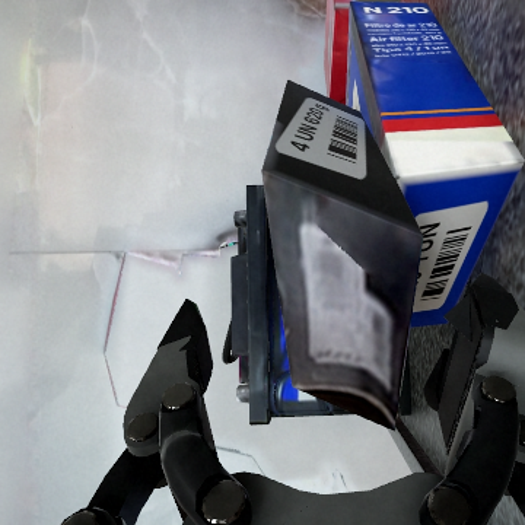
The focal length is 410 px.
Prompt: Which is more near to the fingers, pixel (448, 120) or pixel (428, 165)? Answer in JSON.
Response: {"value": "pixel (428, 165)"}

